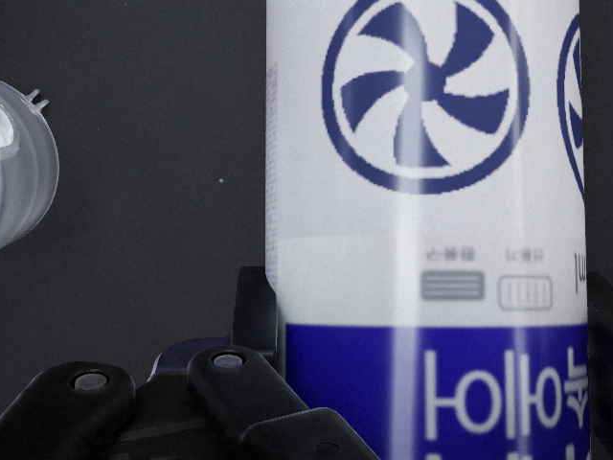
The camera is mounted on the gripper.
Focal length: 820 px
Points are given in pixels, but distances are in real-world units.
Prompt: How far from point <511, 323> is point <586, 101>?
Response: That's roughly 16 centimeters.

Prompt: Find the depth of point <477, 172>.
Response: The depth is 13 centimeters.

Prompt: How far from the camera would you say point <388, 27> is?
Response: About 13 centimeters.

